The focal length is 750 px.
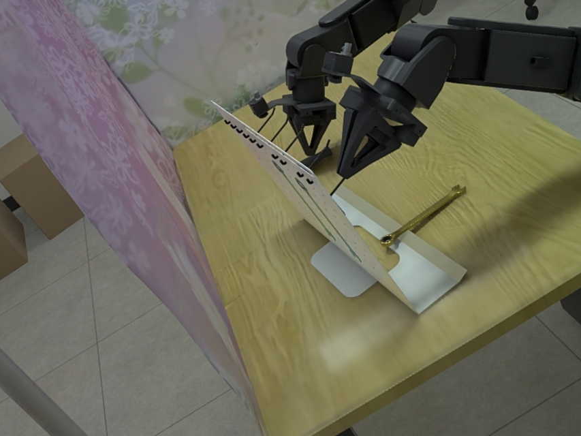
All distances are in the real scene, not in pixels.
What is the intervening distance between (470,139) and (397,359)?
0.45m

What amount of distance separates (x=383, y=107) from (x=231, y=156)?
729mm

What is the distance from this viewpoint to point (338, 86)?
1606 mm

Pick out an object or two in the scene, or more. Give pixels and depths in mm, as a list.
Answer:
- white pegboard (430,275): 1018 mm
- gold wrench (419,217): 1110 mm

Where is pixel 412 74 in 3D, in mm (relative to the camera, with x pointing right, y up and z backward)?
(140, 165, -862)

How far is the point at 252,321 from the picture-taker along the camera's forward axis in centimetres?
112.7

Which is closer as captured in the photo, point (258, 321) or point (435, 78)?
point (435, 78)

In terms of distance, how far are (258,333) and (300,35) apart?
0.51m

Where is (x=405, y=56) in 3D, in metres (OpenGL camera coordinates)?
(0.137, 0.193, -0.893)

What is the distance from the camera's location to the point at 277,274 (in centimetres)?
118.8

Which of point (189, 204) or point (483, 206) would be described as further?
point (189, 204)

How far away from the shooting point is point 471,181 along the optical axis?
1.14 meters

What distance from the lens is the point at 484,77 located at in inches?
35.94

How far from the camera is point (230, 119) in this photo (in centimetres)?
109.5

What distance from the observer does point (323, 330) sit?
1.04m

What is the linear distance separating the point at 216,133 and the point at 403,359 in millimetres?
915

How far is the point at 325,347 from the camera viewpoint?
1.01 meters

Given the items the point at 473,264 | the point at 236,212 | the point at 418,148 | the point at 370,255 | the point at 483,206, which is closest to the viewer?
the point at 370,255
